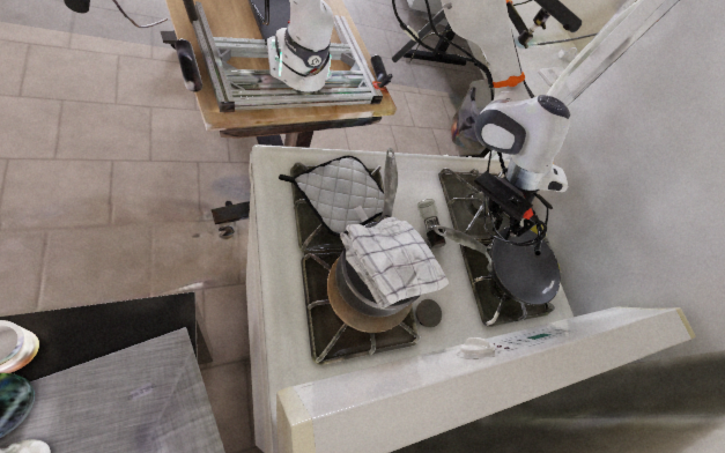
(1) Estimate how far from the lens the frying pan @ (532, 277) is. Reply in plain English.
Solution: Estimated at 85.7 cm.
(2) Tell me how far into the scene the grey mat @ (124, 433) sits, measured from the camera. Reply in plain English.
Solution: 72.2 cm.
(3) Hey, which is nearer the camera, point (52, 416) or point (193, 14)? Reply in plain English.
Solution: Pretty sure it's point (52, 416).
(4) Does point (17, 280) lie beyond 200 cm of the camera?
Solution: no
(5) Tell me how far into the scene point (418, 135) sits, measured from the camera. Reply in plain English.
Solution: It's about 229.8 cm away.
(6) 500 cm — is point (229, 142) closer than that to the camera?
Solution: yes
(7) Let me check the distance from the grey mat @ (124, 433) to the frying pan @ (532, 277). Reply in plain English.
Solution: 88.7 cm
